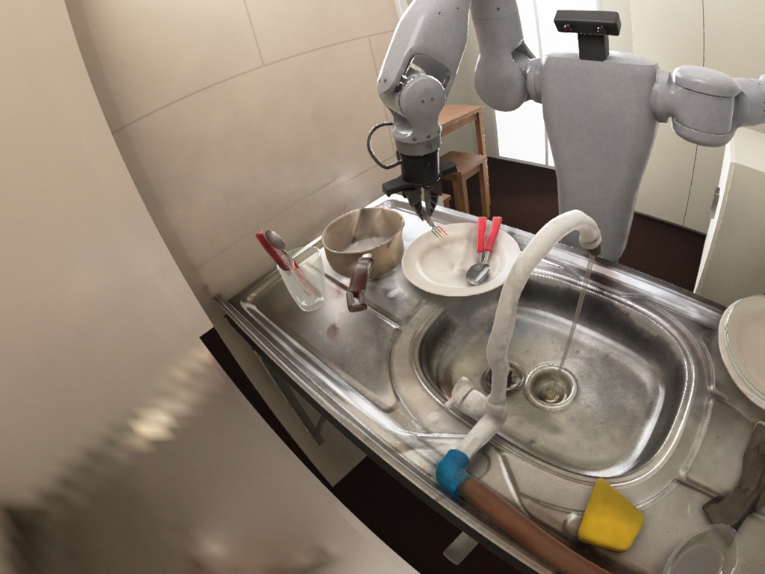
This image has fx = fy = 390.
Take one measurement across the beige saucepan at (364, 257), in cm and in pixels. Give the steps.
Actual span ≈ 15.4 cm
Edge pixels: (334, 270), (403, 241)
Span in the image = √((403 - 334)² + (270 - 241)²) = 75 px
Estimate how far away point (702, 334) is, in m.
0.488
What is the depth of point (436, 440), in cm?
48.6
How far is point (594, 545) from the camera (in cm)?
32.2
